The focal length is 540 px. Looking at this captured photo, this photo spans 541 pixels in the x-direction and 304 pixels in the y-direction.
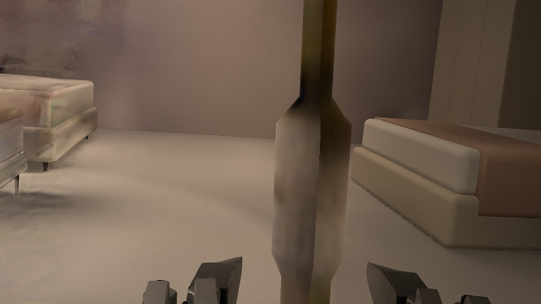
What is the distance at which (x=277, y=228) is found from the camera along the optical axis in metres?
0.198

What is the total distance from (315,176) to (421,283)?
5.1cm

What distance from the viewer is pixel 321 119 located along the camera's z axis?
0.606 ft

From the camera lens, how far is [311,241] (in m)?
0.191

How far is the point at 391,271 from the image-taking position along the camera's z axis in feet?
0.646

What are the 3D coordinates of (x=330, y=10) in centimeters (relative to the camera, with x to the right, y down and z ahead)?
(2.1, -4.8, 18.3)

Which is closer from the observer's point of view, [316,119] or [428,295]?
[428,295]

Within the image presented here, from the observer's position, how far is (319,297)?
202 mm

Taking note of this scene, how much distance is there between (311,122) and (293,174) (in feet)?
0.065

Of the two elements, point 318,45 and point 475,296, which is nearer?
point 475,296

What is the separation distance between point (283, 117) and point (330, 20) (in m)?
0.038

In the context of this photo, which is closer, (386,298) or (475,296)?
(475,296)

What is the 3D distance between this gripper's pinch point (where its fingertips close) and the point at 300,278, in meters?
0.035

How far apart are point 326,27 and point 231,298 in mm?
99

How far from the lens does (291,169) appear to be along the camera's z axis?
0.189 metres

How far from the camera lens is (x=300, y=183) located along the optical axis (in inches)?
7.39

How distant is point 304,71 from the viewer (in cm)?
18.9

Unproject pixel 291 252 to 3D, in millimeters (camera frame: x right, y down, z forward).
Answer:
(8, 37, 194)

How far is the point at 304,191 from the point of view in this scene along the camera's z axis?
188mm

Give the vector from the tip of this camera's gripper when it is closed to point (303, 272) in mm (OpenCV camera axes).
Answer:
(-2, -5, -37)

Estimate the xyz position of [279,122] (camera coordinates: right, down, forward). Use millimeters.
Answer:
(3, -11, 193)

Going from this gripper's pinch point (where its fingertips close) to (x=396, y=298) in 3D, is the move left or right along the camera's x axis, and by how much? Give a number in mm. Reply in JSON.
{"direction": "right", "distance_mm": 25}

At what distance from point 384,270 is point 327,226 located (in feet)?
0.094

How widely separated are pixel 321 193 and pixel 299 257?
2.5 centimetres
